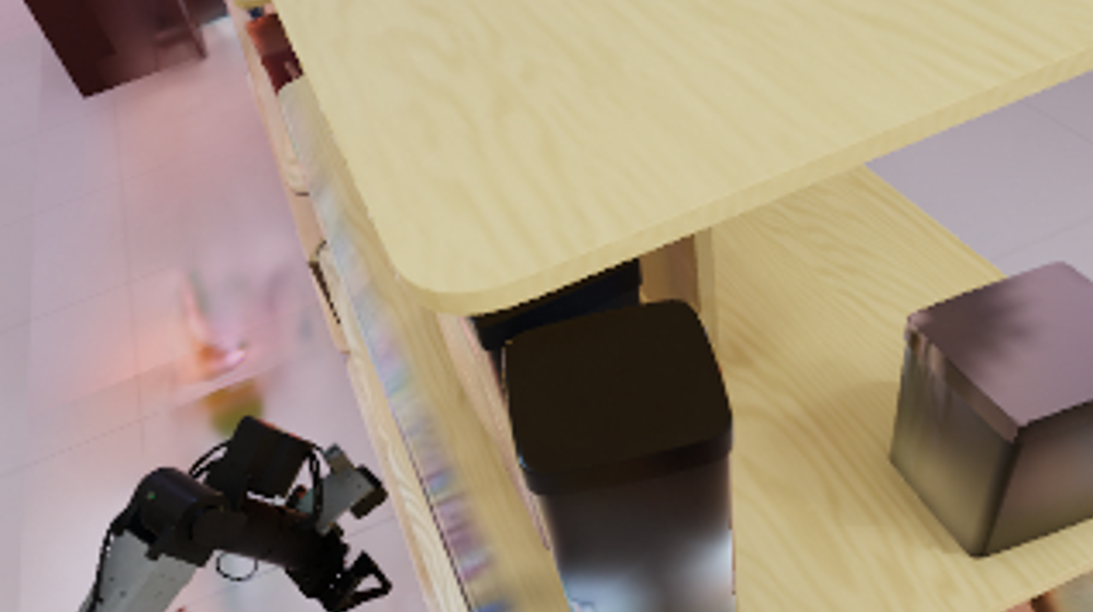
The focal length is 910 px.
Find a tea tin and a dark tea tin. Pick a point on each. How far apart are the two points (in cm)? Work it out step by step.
Tea tin: at (1056, 489), depth ≈ 63.4 cm
Dark tea tin: at (671, 610), depth ≈ 60.0 cm
Offset across the image ≈ 28.5 cm
Depth offset = 63.4 - 60.0 = 3.4 cm
Straight-line distance = √(offset across the image² + depth offset²) = √(28.5² + 3.4²) = 28.7 cm
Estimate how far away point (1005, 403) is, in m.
0.571
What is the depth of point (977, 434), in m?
0.608
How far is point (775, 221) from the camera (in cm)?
98.3
